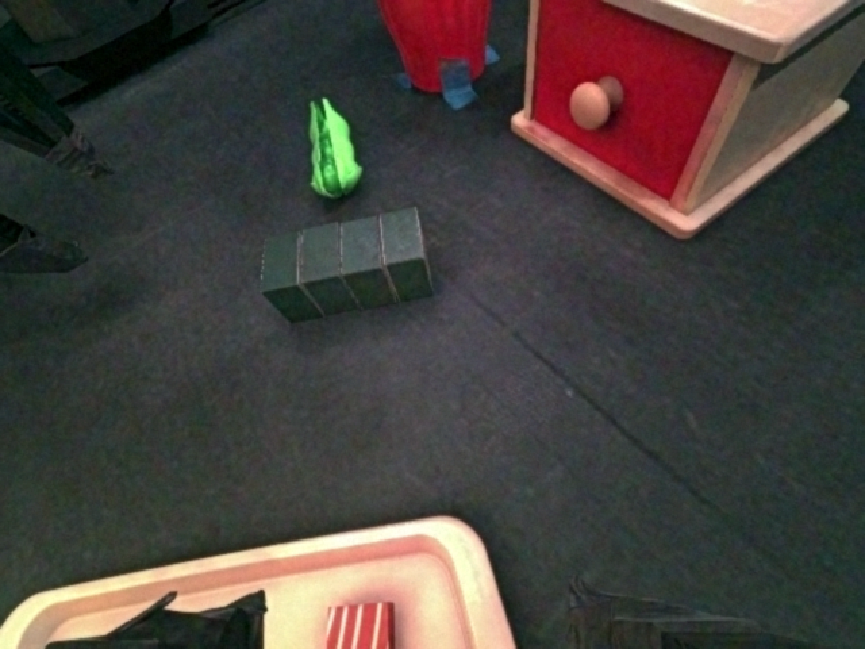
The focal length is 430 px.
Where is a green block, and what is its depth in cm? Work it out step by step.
Location: (277, 287)
Opposite edges: (274, 236), (297, 321)
Size in the image = sqrt((297 - 274)^2 + (321 - 236)^2) = 88 px
Actual size: about 5.0 cm
Depth = focal length * actual size / size in the image = 430 * 5.0 / 88 = 24.4 cm
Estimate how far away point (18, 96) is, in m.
0.218
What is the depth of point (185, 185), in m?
0.346
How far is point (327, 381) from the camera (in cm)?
23.9
